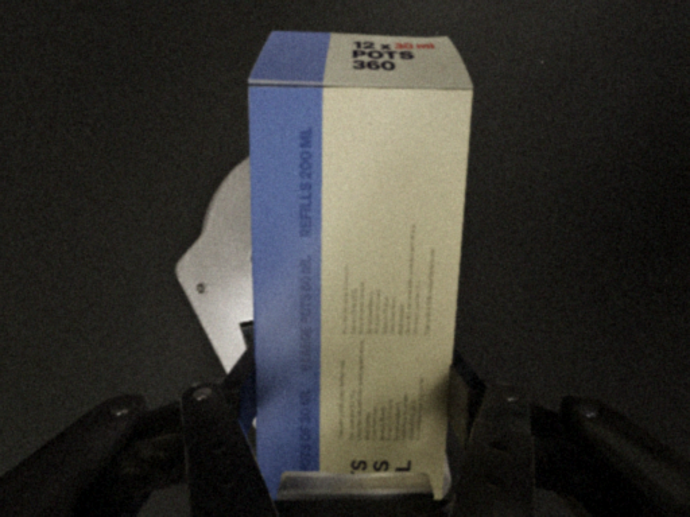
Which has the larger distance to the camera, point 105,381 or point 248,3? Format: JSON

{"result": "point 105,381"}

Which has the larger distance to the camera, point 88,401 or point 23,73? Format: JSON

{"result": "point 88,401"}

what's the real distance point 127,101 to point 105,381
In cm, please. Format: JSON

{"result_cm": 22}

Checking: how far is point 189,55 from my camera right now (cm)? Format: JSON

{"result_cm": 21}

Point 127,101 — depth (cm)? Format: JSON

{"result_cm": 21}

